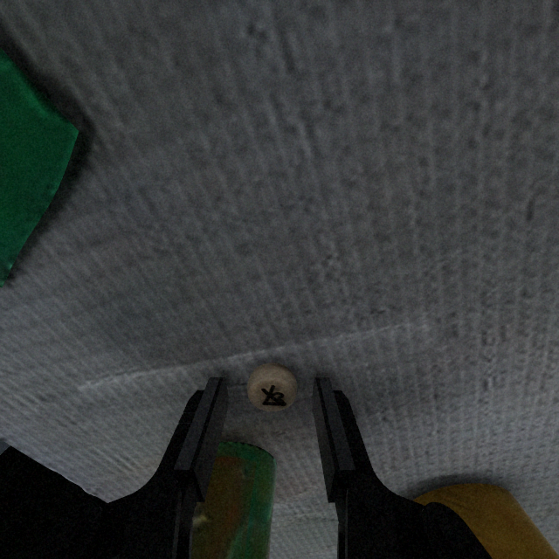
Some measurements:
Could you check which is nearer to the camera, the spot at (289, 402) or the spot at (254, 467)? the spot at (289, 402)
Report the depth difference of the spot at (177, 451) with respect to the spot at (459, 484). -8.0 centimeters
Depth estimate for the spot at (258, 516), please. 11.1 centimeters
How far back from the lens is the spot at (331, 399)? 8.6 centimeters
